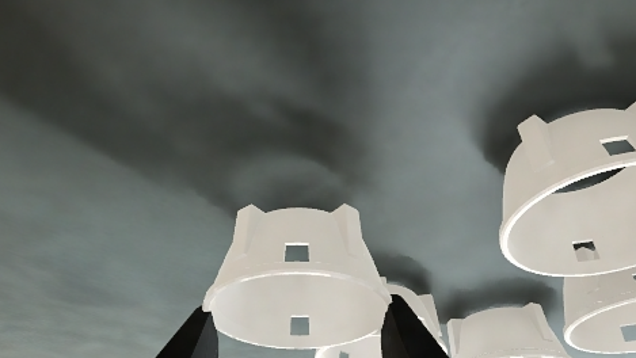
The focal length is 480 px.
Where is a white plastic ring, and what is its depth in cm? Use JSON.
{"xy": [246, 296], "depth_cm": 11.1}
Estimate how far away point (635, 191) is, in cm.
10.1
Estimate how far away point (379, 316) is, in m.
0.102
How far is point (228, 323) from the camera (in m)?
0.105
